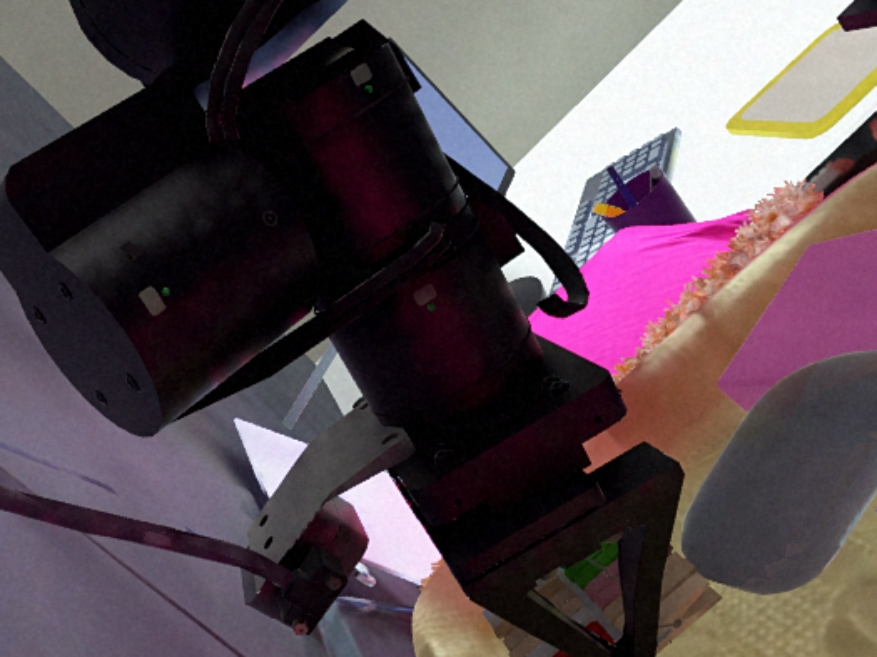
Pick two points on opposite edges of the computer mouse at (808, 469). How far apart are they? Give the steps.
Real size: about 5.1 cm
Edge pixels: (740, 424), (866, 508)
Size in pixels = sqrt((866 - 740)^2 + (508 - 424)^2) = 151 px
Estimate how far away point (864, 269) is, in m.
0.344
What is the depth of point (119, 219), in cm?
22.1
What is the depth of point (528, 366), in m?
0.281
